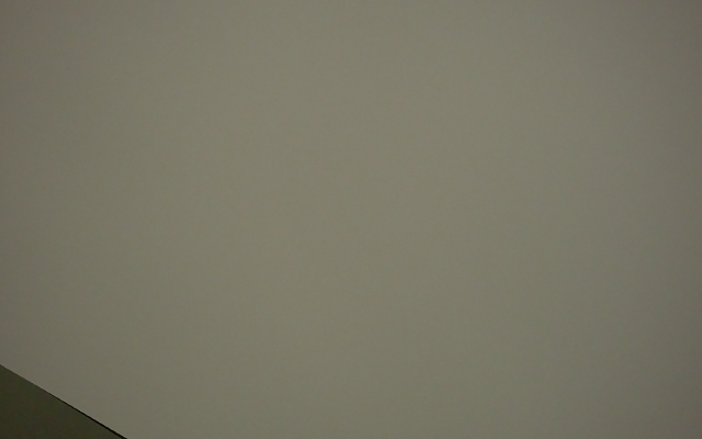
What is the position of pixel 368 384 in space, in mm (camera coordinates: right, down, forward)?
(8, 82, 1329)

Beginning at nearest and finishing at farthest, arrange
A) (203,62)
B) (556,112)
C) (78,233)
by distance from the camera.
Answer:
(556,112)
(203,62)
(78,233)

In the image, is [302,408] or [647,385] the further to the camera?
[302,408]

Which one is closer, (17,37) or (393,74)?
(393,74)

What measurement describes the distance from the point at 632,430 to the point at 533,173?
5.14 inches

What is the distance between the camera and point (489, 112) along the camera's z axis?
119.1 centimetres

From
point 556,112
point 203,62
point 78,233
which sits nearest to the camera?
point 556,112

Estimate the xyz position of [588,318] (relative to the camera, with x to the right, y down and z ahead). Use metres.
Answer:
(0.107, 0.045, 1.211)

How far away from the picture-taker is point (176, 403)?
1435mm

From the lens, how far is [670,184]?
114.5 centimetres

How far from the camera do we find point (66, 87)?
1.36 metres

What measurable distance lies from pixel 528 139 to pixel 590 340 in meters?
0.10

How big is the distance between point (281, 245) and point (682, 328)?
23.2 centimetres

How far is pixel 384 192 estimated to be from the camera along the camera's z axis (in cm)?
125.7

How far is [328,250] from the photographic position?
4.267 ft

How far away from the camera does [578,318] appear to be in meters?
1.22

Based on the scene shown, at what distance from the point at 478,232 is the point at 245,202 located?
5.70 inches

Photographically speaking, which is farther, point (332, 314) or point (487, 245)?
point (332, 314)

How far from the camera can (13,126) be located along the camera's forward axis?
55.30 inches

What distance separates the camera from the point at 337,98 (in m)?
1.25

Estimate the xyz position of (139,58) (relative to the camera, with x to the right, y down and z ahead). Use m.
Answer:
(-0.104, -0.079, 1.320)

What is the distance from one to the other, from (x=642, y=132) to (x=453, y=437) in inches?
9.07

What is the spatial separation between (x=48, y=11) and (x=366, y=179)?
7.82 inches
